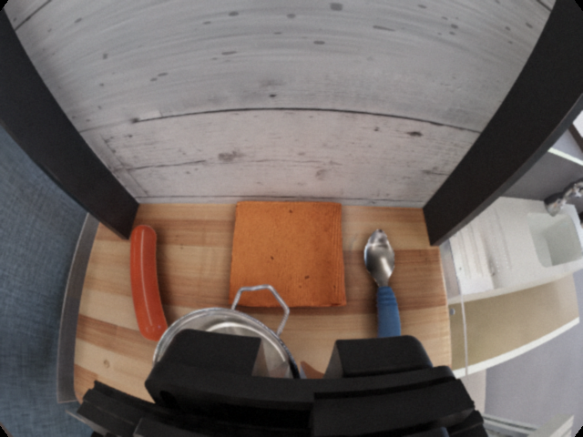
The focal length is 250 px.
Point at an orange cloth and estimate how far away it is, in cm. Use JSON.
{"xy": [302, 267], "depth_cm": 20.8}
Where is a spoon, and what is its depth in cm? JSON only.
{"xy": [381, 263], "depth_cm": 21.6}
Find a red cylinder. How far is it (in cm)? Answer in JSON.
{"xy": [155, 323], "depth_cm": 17.0}
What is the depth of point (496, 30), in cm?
7.0
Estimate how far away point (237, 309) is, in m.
0.20
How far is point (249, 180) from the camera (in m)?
0.21
